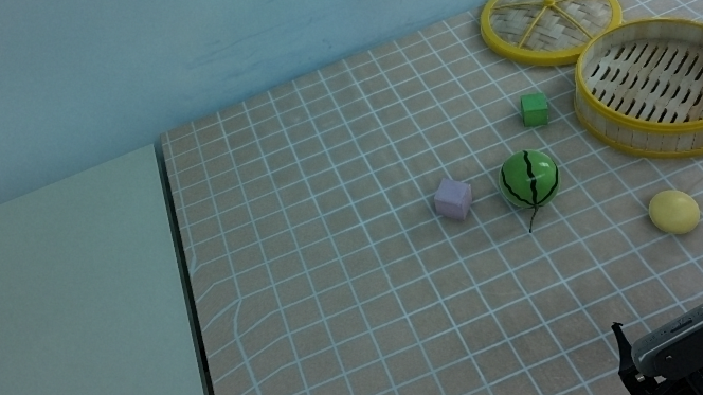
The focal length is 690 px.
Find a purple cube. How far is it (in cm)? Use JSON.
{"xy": [448, 201], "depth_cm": 90.4}
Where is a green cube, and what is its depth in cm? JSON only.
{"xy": [536, 107], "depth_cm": 98.6}
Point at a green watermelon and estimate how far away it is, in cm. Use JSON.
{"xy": [525, 176], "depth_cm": 86.3}
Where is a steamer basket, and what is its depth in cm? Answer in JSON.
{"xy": [689, 45], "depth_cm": 100.8}
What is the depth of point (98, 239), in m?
1.072
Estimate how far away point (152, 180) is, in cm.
113.5
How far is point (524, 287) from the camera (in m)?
0.836
